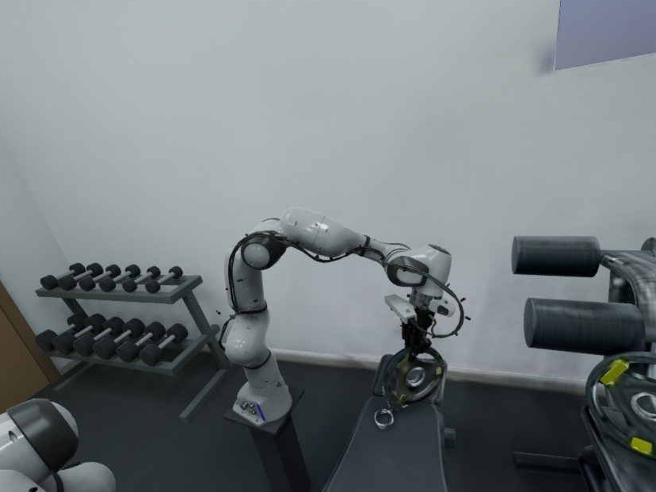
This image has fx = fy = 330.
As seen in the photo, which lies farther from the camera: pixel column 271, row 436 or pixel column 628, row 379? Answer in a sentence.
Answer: Given pixel column 271, row 436 and pixel column 628, row 379, the farther one from the lens is pixel column 271, row 436.
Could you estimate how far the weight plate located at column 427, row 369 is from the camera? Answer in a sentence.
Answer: The estimated depth of the weight plate located at column 427, row 369 from the camera is 101 cm.
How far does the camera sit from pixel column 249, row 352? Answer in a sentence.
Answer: The distance between the camera and pixel column 249, row 352 comes out to 95 cm.
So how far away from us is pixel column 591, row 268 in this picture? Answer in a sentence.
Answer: In camera coordinates, pixel column 591, row 268 has a depth of 107 cm.
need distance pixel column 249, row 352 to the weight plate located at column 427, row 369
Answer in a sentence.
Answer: Pixel column 249, row 352 and the weight plate located at column 427, row 369 are 55 cm apart.
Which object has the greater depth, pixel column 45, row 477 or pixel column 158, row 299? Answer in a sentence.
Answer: Given pixel column 45, row 477 and pixel column 158, row 299, the farther one from the lens is pixel column 158, row 299.
